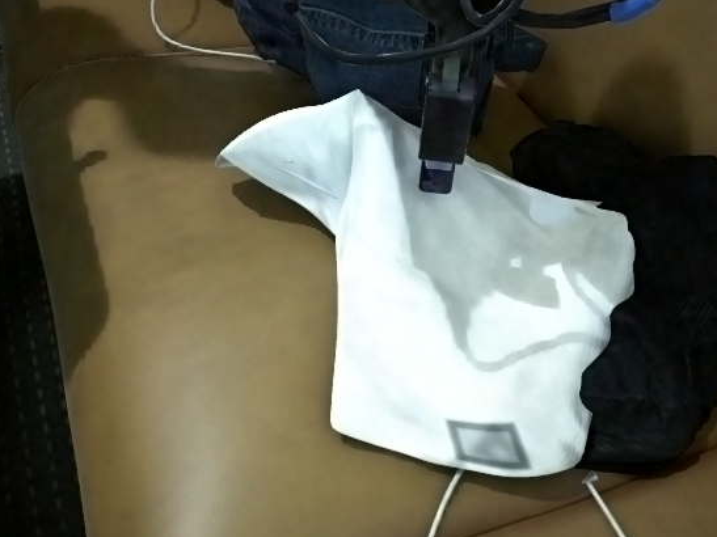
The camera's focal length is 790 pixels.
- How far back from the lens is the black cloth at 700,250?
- 56.7cm or so.
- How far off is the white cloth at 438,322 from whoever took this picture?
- Roughly 51.5cm from the viewpoint.
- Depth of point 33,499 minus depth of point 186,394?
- Around 43.0cm deeper.
